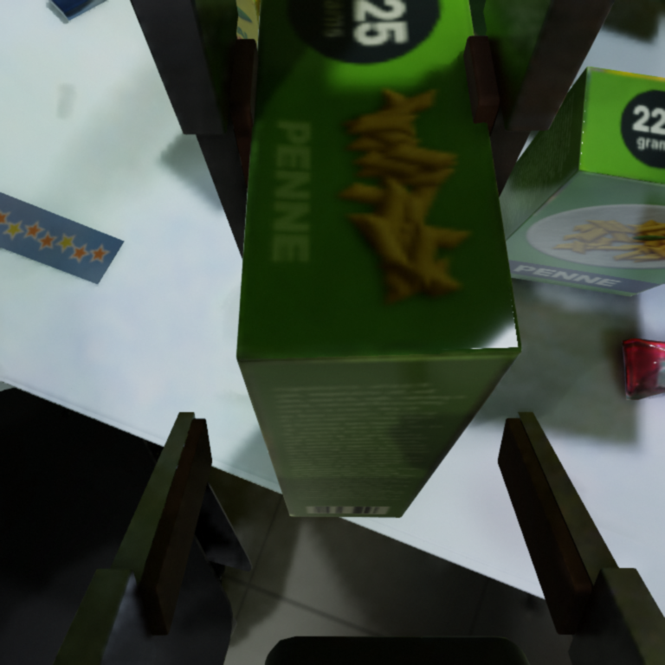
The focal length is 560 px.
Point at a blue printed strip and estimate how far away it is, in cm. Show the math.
Pixel: (64, 235)
Endpoints: (43, 264), (62, 216)
Span in pixels = sqrt((62 - 43)**2 + (264 - 216)**2) = 52 px
Actual span ~ 3.1 cm
Depth = focal length * actual span / span in pixels = 560 * 3.1 / 52 = 33.4 cm
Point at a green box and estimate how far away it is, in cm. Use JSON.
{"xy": [353, 126], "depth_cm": 8.7}
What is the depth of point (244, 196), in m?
0.099
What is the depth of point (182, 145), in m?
0.350
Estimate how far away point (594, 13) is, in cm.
6.3
